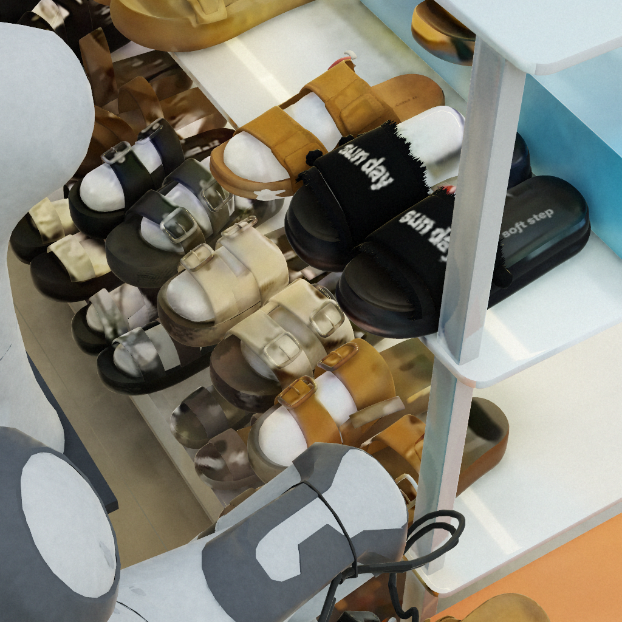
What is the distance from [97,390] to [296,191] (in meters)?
1.050

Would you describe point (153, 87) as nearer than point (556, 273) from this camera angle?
No

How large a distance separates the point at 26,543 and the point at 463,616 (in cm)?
88.4

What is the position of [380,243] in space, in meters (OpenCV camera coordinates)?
(0.059, -0.057, 1.154)

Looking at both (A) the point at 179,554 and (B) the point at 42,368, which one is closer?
(A) the point at 179,554

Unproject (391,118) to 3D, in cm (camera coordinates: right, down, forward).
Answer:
(7.6, -18.1, 128.0)

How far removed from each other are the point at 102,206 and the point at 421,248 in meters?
0.644

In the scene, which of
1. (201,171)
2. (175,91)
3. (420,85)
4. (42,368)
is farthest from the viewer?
(42,368)

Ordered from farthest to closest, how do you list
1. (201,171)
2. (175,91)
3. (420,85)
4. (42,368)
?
(42,368) → (175,91) → (201,171) → (420,85)

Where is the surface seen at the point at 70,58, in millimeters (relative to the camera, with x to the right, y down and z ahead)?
(-140, -148, 796)

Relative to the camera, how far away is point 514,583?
1.391m

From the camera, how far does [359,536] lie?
883 millimetres

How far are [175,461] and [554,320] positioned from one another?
3.442 ft

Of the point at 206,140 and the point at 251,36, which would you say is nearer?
the point at 251,36

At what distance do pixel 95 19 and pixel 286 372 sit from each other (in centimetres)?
70.8

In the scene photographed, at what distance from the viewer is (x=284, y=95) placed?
1.370m

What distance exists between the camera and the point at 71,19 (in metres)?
1.862

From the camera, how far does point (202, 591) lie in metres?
0.752

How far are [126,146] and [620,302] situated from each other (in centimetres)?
73.7

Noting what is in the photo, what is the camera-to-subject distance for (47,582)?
0.551m

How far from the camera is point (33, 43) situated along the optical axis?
0.780 meters

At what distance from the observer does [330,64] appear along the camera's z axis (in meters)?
1.404

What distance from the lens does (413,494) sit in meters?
1.406
